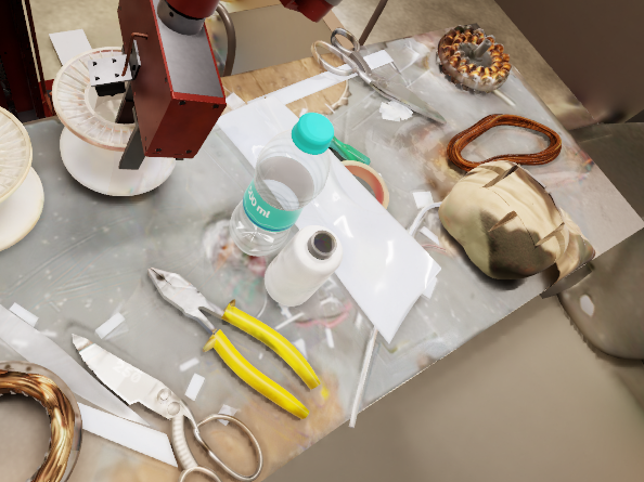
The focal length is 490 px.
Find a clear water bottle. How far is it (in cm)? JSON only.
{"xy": [281, 191], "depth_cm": 45.9}
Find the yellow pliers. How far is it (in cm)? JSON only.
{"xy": [190, 299], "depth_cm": 54.1}
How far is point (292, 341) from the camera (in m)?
0.568
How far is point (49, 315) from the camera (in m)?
0.511
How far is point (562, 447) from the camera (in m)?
1.745
